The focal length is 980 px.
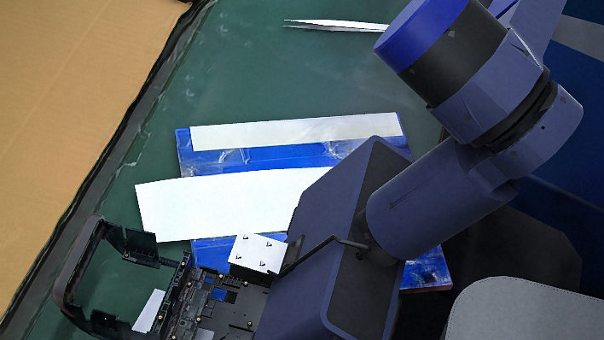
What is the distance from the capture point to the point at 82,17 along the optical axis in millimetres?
952

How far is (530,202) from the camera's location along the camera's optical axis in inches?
49.44

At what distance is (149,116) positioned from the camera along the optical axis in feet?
2.90

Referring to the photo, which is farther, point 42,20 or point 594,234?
point 594,234

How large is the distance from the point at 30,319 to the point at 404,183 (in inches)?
13.62

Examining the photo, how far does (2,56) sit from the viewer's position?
914 mm

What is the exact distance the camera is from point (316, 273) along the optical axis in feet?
1.90

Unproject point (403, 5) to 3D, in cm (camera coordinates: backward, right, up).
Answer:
(-101.9, 10.7, 17.2)

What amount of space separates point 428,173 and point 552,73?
89.4cm

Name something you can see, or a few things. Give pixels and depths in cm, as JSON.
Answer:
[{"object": "flat blue rectangle", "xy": [329, 141], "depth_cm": 87.5}, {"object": "metal tweezers", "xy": [374, 27], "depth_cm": 98.4}]

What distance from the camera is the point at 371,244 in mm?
571

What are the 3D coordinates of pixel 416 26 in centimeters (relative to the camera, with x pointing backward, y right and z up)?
(-45.9, 5.4, 6.7)

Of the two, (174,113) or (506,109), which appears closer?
(506,109)

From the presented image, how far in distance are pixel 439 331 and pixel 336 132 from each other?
74.3 cm

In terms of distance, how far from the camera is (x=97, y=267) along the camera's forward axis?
776mm

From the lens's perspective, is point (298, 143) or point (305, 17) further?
point (305, 17)

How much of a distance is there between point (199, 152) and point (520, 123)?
427 mm

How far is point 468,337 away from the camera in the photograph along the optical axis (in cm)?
117.0
